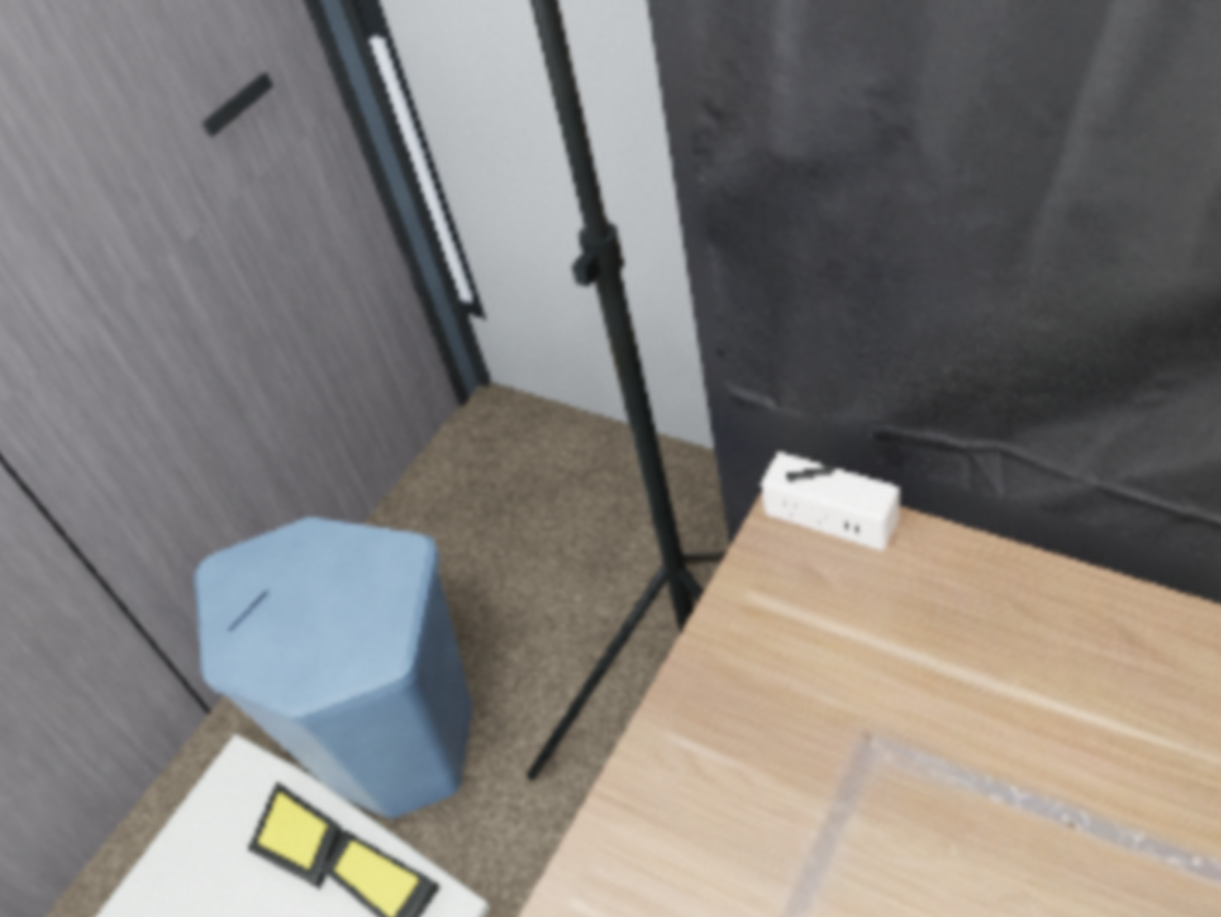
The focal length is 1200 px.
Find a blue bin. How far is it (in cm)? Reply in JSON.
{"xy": [384, 736], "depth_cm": 170.1}
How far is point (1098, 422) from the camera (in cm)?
110.3
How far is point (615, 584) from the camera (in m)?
2.153
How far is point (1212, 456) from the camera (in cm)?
106.6
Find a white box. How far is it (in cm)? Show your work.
Position in the image: (826, 498)
Edges: (763, 479), (896, 520)
Apparent size = √((896 - 763)² + (520 - 479)²) = 139 px
Physical size ≈ 13.9 cm
Depth = focal length · physical size / apparent size = 1200 · 13.9 / 139 = 120.0 cm
